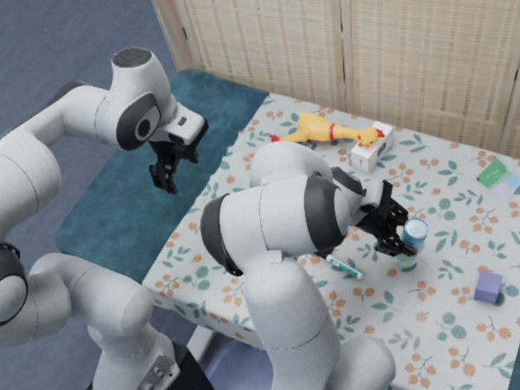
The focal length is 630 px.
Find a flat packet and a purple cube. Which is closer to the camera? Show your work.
Flat packet: at (509, 182), depth ≈ 167.4 cm
Purple cube: at (486, 290), depth ≈ 146.0 cm
Depths: 146.0 < 167.4
Closer to the camera: purple cube
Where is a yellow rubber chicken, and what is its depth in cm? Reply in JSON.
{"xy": [322, 129], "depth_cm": 174.6}
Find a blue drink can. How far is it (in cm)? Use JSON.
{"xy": [415, 238], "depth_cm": 141.2}
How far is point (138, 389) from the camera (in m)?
1.385
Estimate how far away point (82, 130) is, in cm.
111.5
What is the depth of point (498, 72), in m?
1.743
